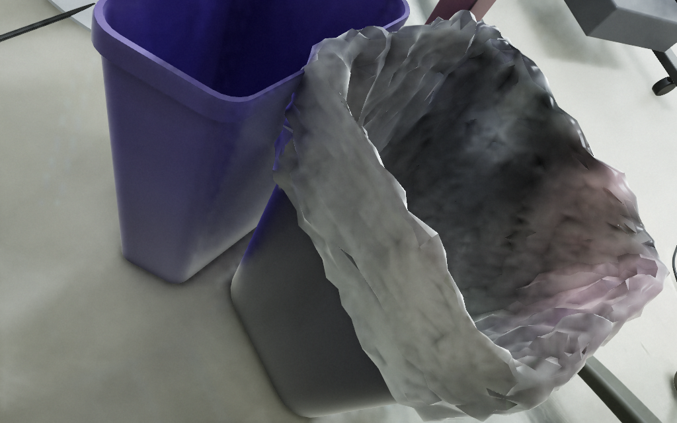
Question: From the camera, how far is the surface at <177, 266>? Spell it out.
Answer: sixty centimetres

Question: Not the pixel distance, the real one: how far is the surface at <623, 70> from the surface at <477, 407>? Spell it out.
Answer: one hundred fifty-five centimetres

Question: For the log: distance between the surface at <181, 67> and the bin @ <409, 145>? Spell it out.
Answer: twenty-six centimetres

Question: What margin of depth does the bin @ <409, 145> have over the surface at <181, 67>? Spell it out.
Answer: nine centimetres

